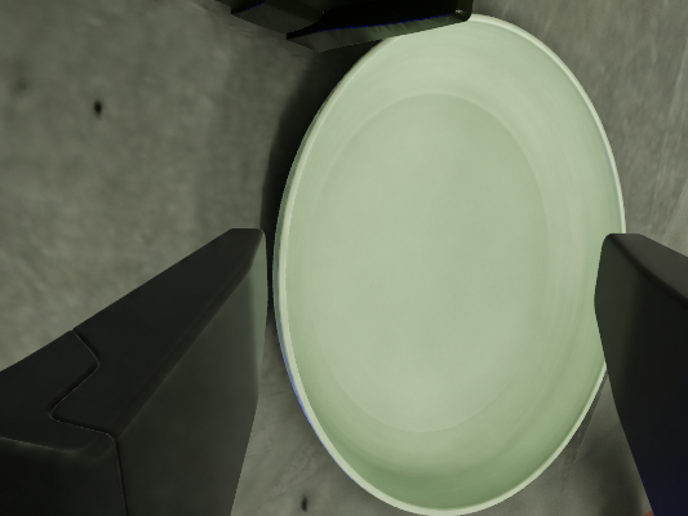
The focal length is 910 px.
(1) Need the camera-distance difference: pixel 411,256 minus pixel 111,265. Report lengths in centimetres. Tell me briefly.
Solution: Depth-wise, pixel 411,256 exceeds pixel 111,265 by 7.5 cm.
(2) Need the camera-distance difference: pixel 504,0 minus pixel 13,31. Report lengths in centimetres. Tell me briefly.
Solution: Depth-wise, pixel 504,0 exceeds pixel 13,31 by 13.1 cm.
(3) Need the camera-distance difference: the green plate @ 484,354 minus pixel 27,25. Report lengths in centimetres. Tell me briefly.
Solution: Depth-wise, the green plate @ 484,354 exceeds pixel 27,25 by 12.5 cm.
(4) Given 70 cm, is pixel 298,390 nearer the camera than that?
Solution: Yep.
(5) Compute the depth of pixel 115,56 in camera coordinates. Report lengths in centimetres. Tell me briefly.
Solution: The range from the camera to pixel 115,56 is 28.8 cm.
